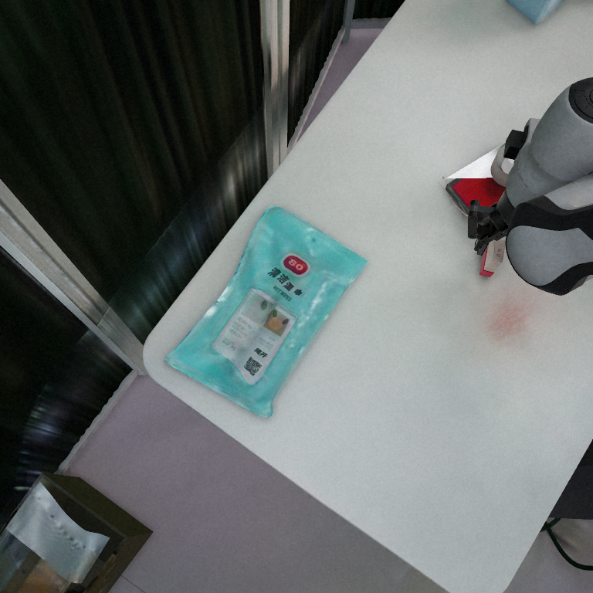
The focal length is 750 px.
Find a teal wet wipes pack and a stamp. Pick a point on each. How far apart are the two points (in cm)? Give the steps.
Teal wet wipes pack: at (259, 301), depth ≈ 104.6 cm
Stamp: at (489, 258), depth ≈ 104.4 cm
Gap in the image plane ≈ 32.8 cm
Depth gap = 104.6 − 104.4 = 0.2 cm
Distance = √(gap in the image plane² + depth gap²) = √(32.8² + 0.2²) = 32.8 cm
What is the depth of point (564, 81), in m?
1.178
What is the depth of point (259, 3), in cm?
113.6
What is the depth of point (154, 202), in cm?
123.2
